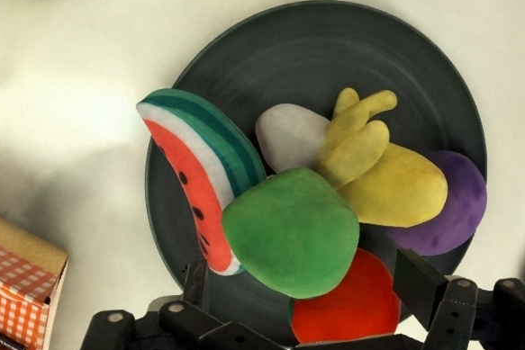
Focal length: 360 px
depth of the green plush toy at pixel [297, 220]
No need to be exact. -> The green plush toy at pixel [297, 220] sits about 16 centimetres away.
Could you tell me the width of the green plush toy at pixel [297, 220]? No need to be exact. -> It measures about 6 centimetres.
